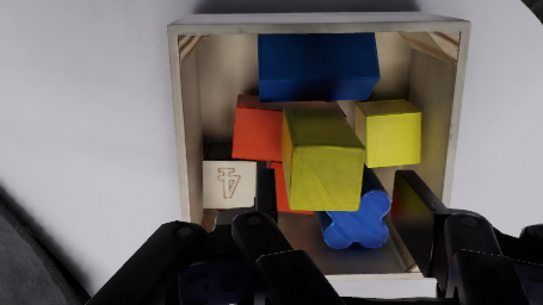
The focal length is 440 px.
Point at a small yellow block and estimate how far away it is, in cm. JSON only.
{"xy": [396, 145], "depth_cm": 23.6}
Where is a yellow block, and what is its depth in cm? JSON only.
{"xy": [315, 168], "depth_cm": 17.6}
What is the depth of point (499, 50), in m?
0.256
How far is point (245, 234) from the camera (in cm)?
11.4
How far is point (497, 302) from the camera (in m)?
0.085
